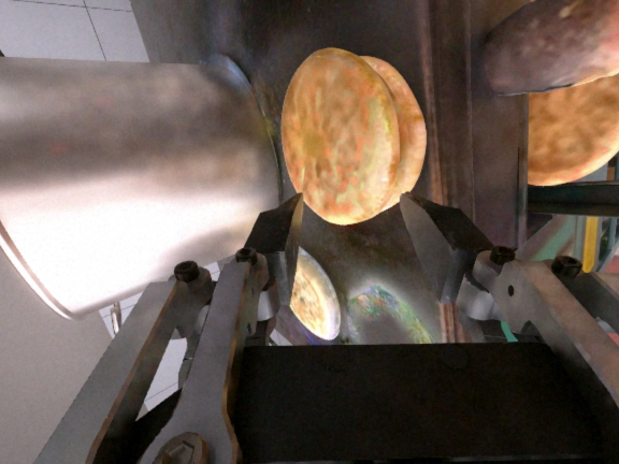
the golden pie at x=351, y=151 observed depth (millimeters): 171
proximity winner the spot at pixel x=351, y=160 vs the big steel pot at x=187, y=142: spot at pixel x=351, y=160
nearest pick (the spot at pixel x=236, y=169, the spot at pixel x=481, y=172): spot at pixel x=481, y=172
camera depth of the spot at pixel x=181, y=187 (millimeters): 295
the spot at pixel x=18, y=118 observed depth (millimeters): 237
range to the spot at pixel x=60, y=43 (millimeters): 1376
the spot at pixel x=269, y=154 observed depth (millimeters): 344
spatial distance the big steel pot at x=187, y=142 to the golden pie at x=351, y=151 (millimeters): 199
